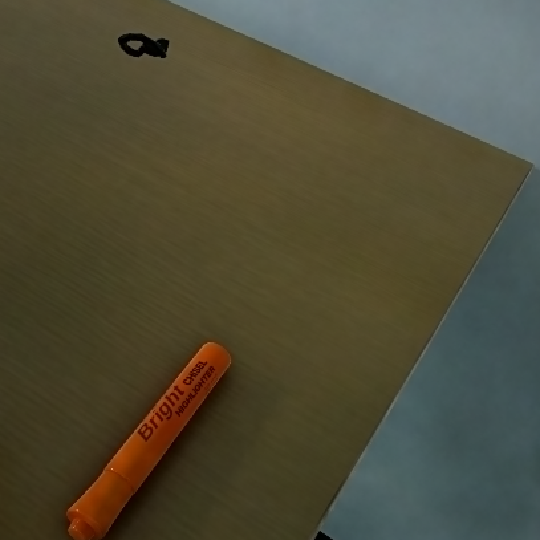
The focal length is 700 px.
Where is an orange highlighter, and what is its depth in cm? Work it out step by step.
Position in the image: (198, 380)
Opposite edges: (156, 404), (184, 425)
Size in pixels = √((184 − 156)² + (425 − 404)²) = 35 px
Physical size ≈ 1.7 cm
Distance = focal length × physical size ÷ size in pixels = 700 × 1.7 ÷ 35 = 34.0 cm
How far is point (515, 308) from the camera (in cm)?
71.2
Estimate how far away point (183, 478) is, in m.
0.339
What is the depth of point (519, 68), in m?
0.586
